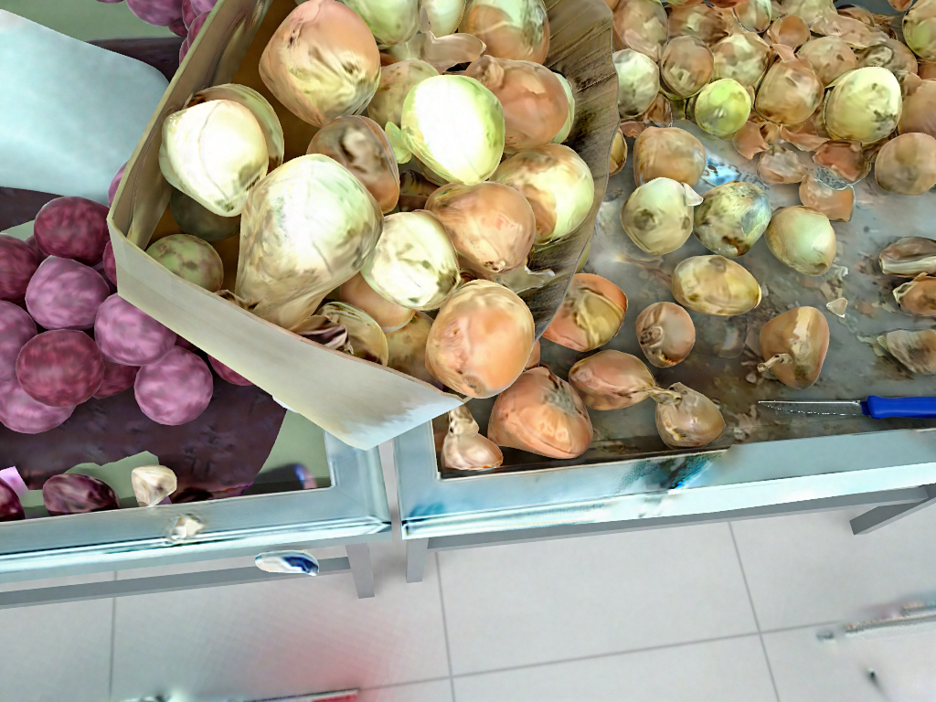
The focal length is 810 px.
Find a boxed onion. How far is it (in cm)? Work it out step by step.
Pixel: (315, 58)
Edge pixels: (279, 26), (371, 99)
Size in the image = sqrt((371 - 279)**2 + (99 - 26)**2) = 117 px
Real size ~ 9.1 cm
Distance from the camera = focal length * real size / size in the image = 810 * 9.1 / 117 = 63.0 cm
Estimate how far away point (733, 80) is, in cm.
109.7
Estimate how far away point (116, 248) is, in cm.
59.5
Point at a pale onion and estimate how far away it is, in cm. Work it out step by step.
Pixel: (810, 249)
Edge pixels: (788, 266), (816, 209)
Size in the image = sqrt((816 - 788)**2 + (266 - 209)**2) = 64 px
Real size ~ 8.2 cm
Distance from the camera = focal length * real size / size in the image = 810 * 8.2 / 64 = 103.8 cm
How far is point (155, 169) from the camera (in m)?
0.641
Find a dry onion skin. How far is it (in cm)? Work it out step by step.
Pixel: (852, 164)
Edge pixels: (827, 141), (863, 177)
Size in the image = sqrt((863 - 827)**2 + (177 - 141)**2) = 51 px
Real size ~ 7.1 cm
Distance from the camera = focal length * real size / size in the image = 810 * 7.1 / 51 = 112.8 cm
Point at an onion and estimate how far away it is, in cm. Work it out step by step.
Pixel: (879, 111)
Edge pixels: (863, 67), (863, 141)
Size in the image = 141 - 67 = 74 px
Real size ~ 9.7 cm
Distance from the camera = focal length * real size / size in the image = 810 * 9.7 / 74 = 106.2 cm
